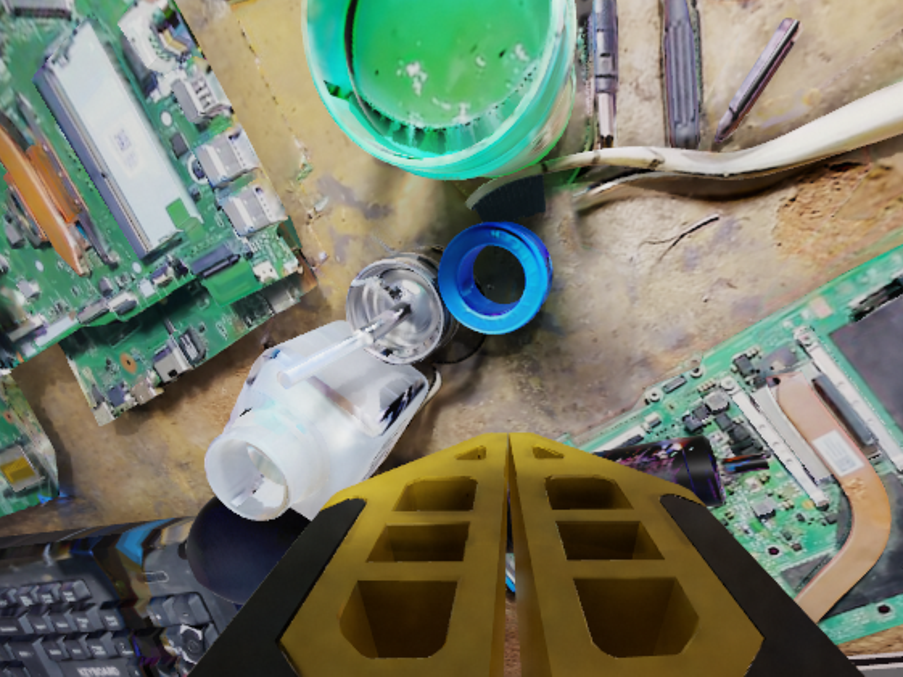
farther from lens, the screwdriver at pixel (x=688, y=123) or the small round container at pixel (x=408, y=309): the small round container
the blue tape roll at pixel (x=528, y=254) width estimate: 4.2 cm
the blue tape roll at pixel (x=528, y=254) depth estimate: 15.7 cm
